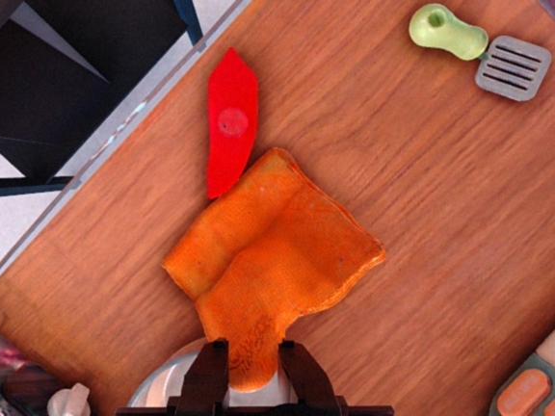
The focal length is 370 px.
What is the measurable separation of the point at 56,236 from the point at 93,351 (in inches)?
3.20

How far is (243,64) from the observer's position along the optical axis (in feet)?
0.709

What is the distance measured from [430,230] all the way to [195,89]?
177 mm

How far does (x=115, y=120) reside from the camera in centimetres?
91.1

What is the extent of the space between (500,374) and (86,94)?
2.386ft

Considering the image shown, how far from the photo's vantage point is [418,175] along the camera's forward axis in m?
0.250

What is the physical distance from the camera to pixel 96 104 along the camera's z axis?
0.737 metres

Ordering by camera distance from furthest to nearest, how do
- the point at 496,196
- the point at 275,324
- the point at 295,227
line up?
the point at 496,196
the point at 295,227
the point at 275,324

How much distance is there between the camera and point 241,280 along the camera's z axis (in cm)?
21.2

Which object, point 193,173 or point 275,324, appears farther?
point 193,173

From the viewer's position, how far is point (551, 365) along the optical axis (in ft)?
0.817

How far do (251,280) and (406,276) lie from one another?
0.362ft

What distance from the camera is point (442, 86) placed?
24.6 centimetres

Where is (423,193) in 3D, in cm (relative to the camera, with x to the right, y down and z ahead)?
(9.4, -1.0, 25.2)

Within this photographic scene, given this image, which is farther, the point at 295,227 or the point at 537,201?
the point at 537,201

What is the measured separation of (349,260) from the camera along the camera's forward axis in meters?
0.199

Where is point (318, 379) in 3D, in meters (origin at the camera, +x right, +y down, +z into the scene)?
(0.015, 0.063, 0.139)
